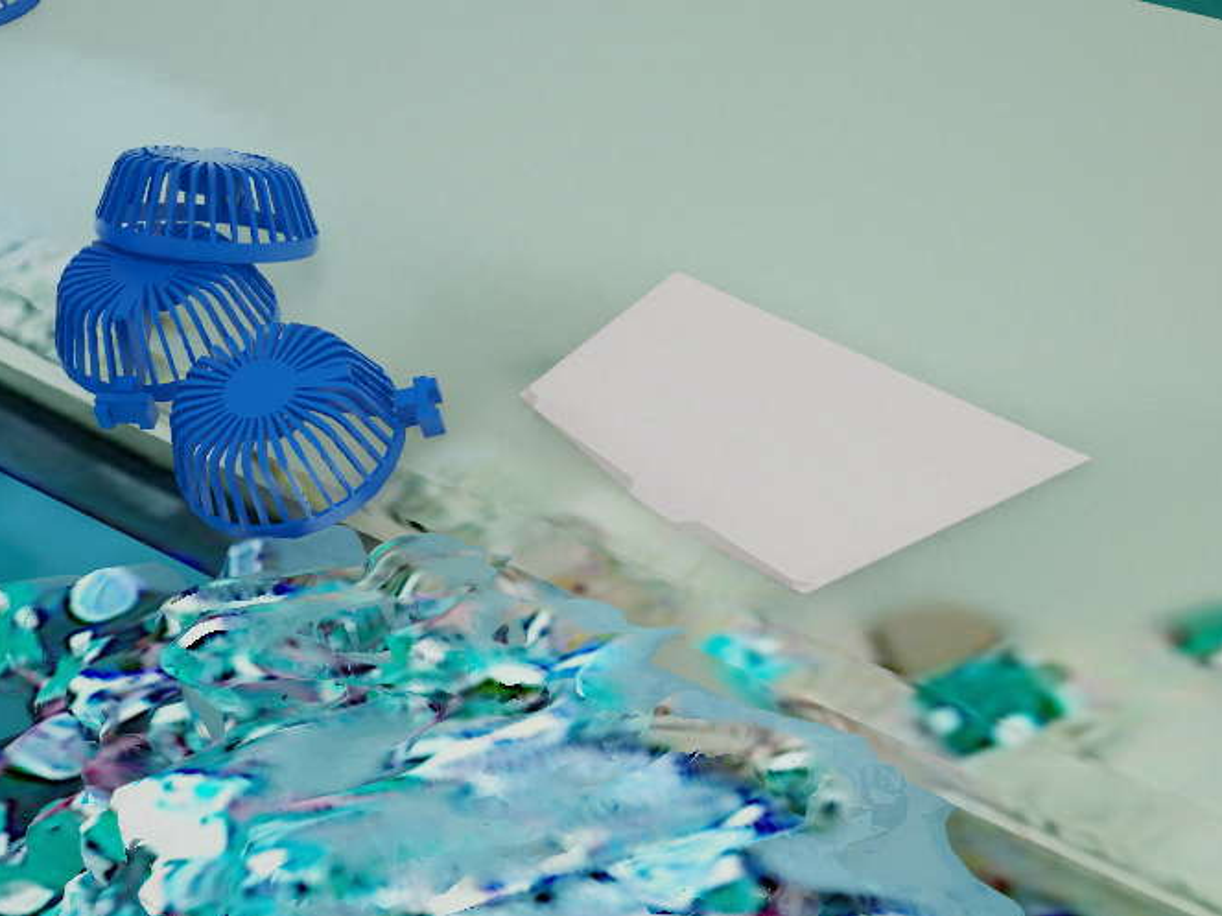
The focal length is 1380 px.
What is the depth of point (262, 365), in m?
0.488
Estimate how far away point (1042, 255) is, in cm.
58.1
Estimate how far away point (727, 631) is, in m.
0.452
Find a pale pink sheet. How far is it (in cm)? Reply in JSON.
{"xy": [769, 419], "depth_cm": 50.5}
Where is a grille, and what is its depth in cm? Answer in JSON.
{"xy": [203, 415], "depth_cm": 48.1}
